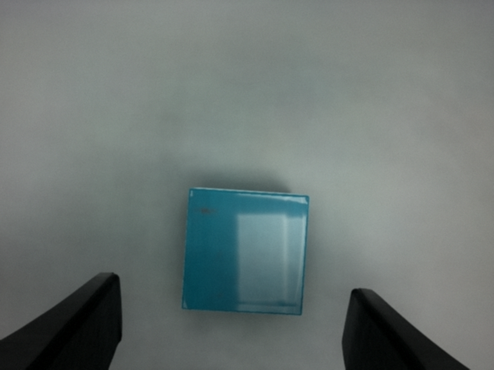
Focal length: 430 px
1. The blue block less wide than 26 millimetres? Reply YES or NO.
NO
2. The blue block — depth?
approximately 139 millimetres
